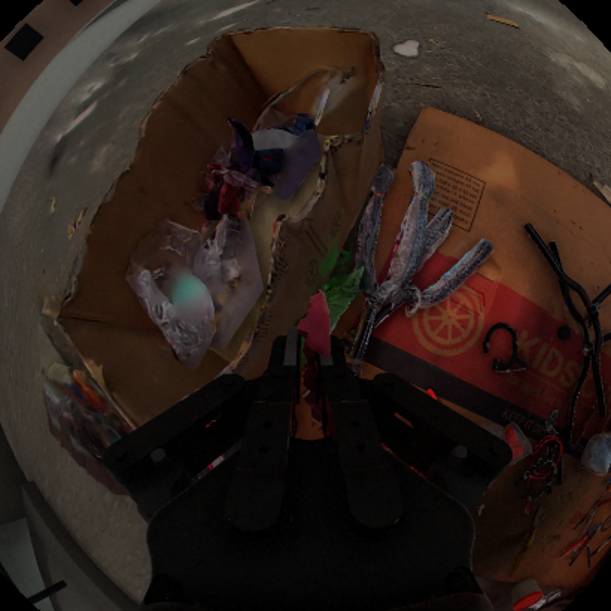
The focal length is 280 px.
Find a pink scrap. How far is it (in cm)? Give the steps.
Pixel: (310, 324)
Edges: (309, 406), (315, 295)
Size in the image = sqrt((315 - 309)^2 + (406 - 295)^2) = 111 px
True size ≈ 5.1 cm
Distance from the camera = focal length * true size / size in the image = 280 * 5.1 / 111 = 12.9 cm
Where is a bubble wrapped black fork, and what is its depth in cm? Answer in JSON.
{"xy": [406, 260], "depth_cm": 51.6}
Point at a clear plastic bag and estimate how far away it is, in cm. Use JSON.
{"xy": [188, 309], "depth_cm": 43.8}
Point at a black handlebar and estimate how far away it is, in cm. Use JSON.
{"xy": [590, 346], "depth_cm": 37.2}
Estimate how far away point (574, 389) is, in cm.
39.8
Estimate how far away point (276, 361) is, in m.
0.119
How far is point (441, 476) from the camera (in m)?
0.065
